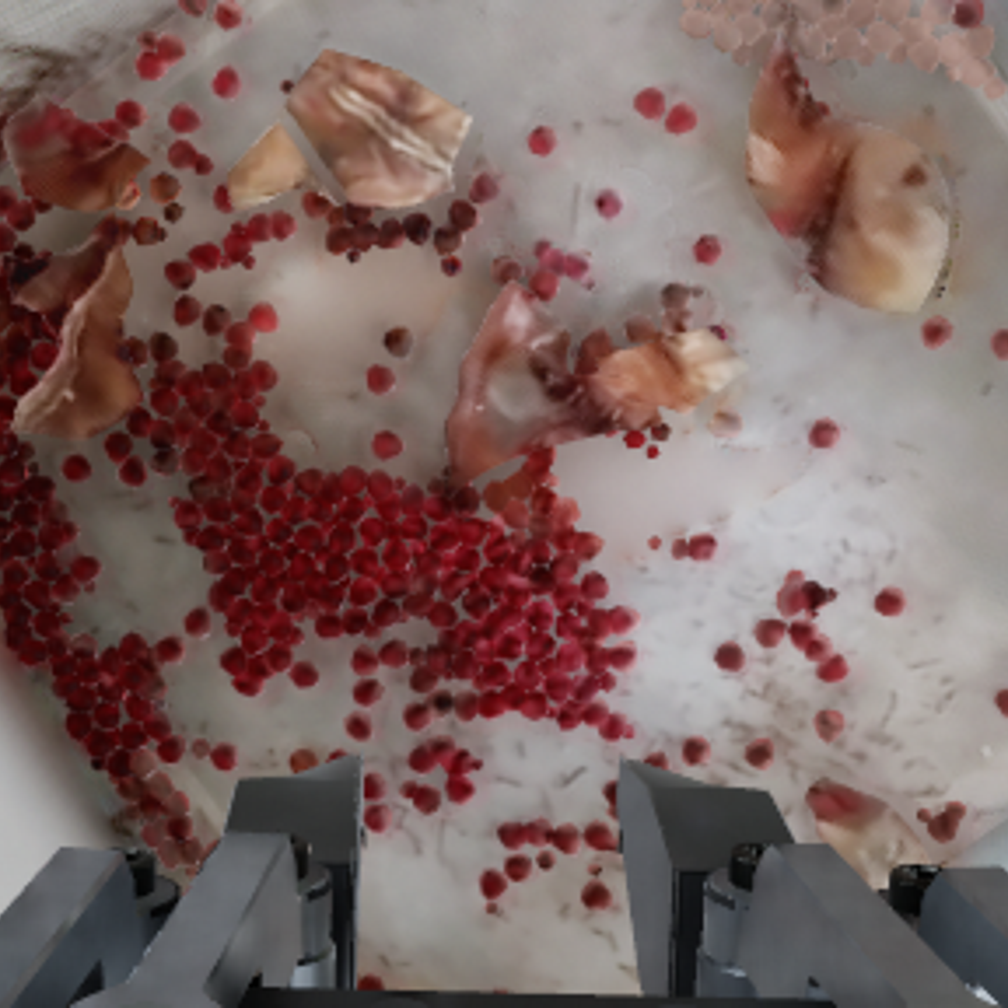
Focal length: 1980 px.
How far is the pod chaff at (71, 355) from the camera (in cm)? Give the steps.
True size ≈ 2.9 cm
Edge pixels: (59, 252), (81, 440)
Size in the image = √((81 − 59)² + (440 − 252)²) = 189 px
Distance = focal length × true size / size in the image = 1980 × 2.9 / 189 = 30.4 cm
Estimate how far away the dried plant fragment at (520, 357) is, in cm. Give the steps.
True size ≈ 2.4 cm
Edge pixels: (499, 294), (551, 447)
Size in the image = √((551 − 499)² + (447 − 294)²) = 162 px
Distance = focal length × true size / size in the image = 1980 × 2.4 / 162 = 29.3 cm
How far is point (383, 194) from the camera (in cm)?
29.4
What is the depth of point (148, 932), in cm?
16.1
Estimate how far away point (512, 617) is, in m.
0.306
